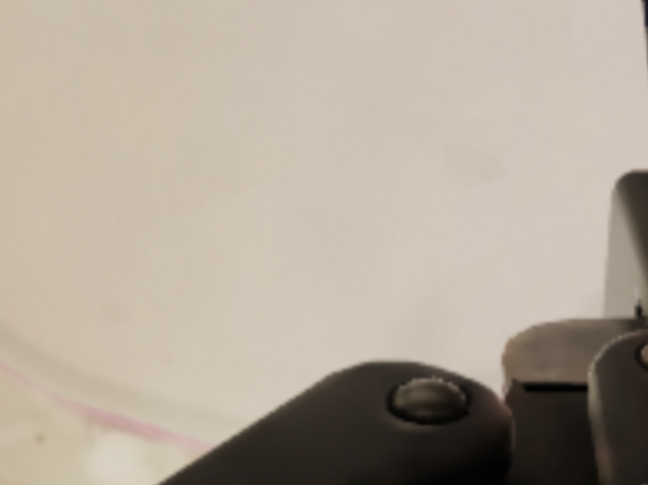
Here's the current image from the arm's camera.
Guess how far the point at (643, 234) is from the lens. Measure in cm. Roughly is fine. ~15 cm.
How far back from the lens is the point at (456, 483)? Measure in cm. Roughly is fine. ~11 cm.
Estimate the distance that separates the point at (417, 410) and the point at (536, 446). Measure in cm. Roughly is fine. ~1 cm.
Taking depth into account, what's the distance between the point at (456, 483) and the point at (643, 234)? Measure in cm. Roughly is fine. ~4 cm.
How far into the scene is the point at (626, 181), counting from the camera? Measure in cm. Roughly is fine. ~16 cm.
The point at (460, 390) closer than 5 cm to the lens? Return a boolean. False
